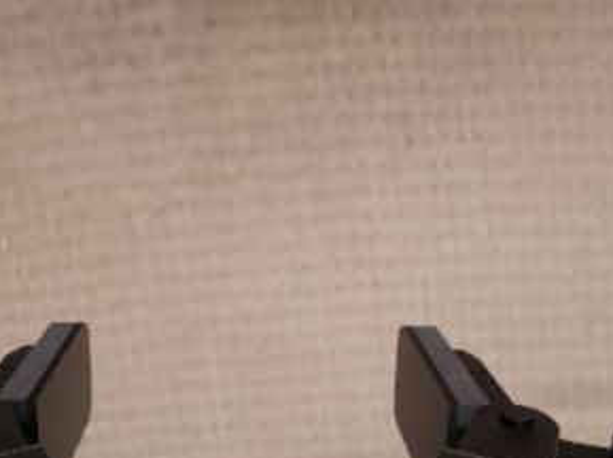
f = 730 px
Prompt: Depth of pixel (293, 310) from the viewer in inches? Tell me briefly.
Response: Somewhere near 13.8 inches.

Prompt: How far away does pixel (416, 406) sit from the point where this was shot in inches? Answer in a sentence.
Response: Pixel (416, 406) sits about 5.4 inches away.

Prompt: Please give distance of pixel (370, 312) from pixel (240, 13). Measure in inches. Tell me briefly.
Response: Estimated: 5.9 inches.

Prompt: Distance of pixel (370, 312) from camera < 20 inches? Answer yes or no.
Response: Yes.

